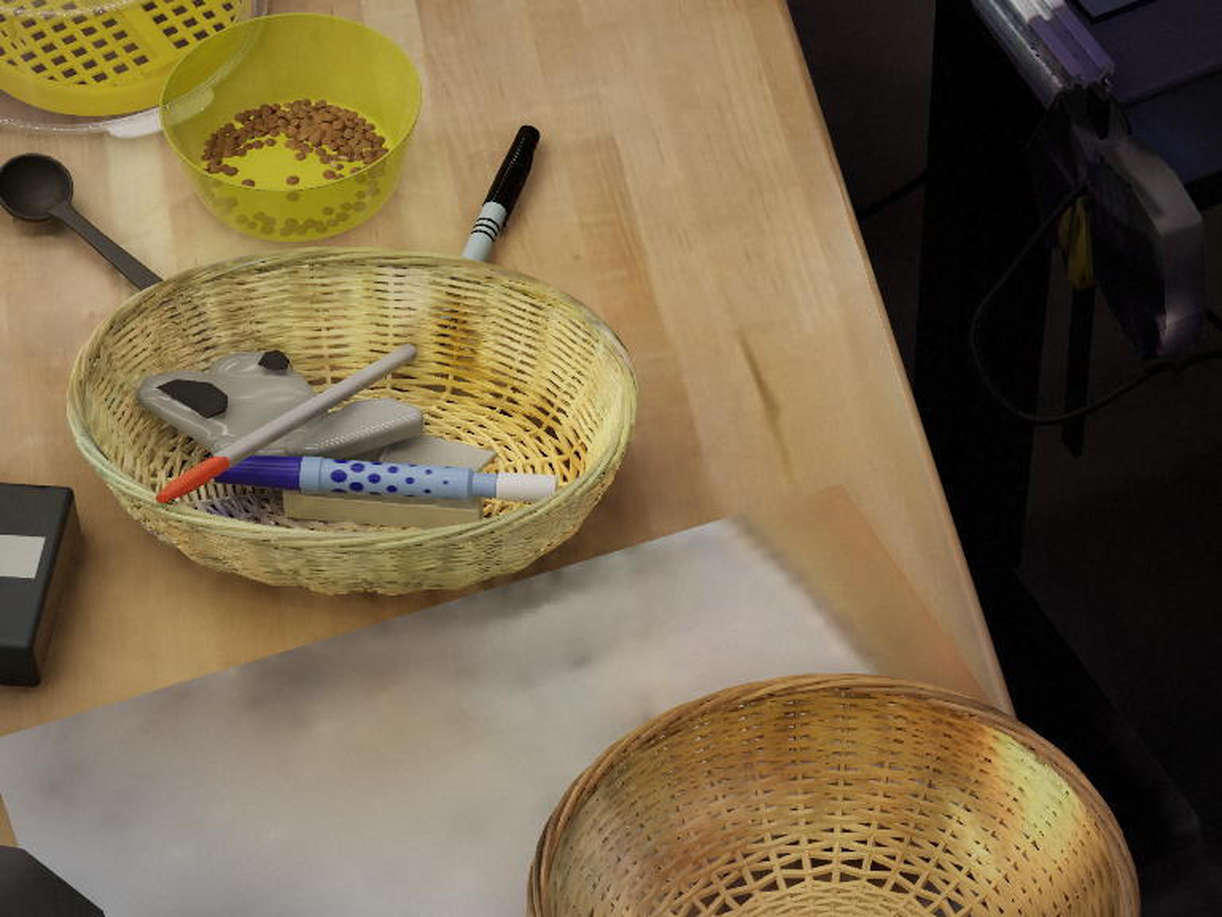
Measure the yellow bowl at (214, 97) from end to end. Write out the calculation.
Physical span ~ 11.6 cm
Opposite edges: (162, 127), (415, 127)
Span in pixels = 415 - 162 = 253 px
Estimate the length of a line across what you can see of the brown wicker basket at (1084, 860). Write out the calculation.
Physical span ~ 20.1 cm
Opposite edges: (563, 795), (1100, 795)
Span in pixels = 1100 - 563 = 537 px
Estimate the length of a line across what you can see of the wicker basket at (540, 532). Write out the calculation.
Physical span ~ 23.4 cm
Opposite edges: (68, 421), (636, 421)
Span in pixels = 636 - 68 = 568 px
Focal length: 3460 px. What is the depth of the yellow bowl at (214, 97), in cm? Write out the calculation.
Distance = focal length * physical span / span in pixels = 3460 * 11.6 / 253 = 158.6 cm
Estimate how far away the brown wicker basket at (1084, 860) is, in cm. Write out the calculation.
Distance = focal length * physical span / span in pixels = 3460 * 20.1 / 537 = 129.5 cm
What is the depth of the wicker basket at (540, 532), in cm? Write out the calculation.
Distance = focal length * physical span / span in pixels = 3460 * 23.4 / 568 = 142.5 cm
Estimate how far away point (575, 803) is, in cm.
128.9
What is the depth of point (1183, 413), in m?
2.761
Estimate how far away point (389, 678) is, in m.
1.411
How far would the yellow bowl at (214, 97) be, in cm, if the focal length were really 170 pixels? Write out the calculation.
Distance = focal length * physical span / span in pixels = 170 * 11.6 / 253 = 7.8 cm
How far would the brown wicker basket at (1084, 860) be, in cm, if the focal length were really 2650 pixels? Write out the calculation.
Distance = focal length * physical span / span in pixels = 2650 * 20.1 / 537 = 99.2 cm
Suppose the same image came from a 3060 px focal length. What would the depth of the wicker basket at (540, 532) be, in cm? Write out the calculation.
Distance = focal length * physical span / span in pixels = 3060 * 23.4 / 568 = 126.1 cm
